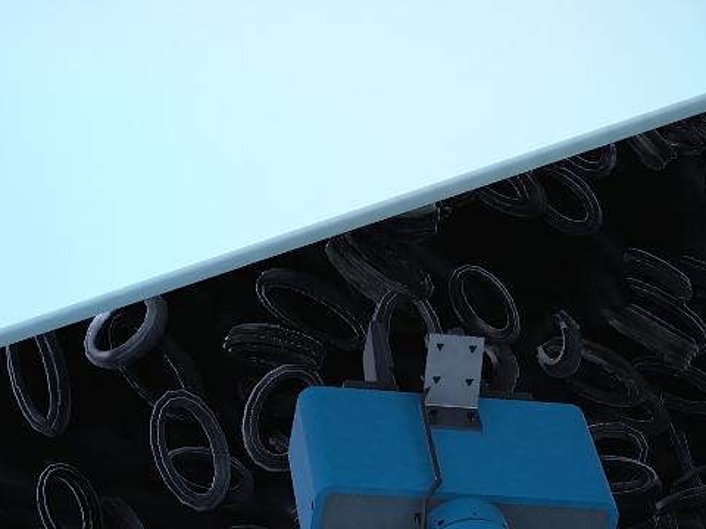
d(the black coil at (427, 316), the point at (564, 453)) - 14.6 centimetres
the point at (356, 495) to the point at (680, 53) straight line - 36.7 centimetres
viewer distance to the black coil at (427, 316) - 127.5 centimetres
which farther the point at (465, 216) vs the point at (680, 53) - the point at (465, 216)
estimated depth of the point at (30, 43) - 81.1 centimetres
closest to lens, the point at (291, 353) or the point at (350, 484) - the point at (350, 484)
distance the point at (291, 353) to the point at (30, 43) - 49.0 centimetres
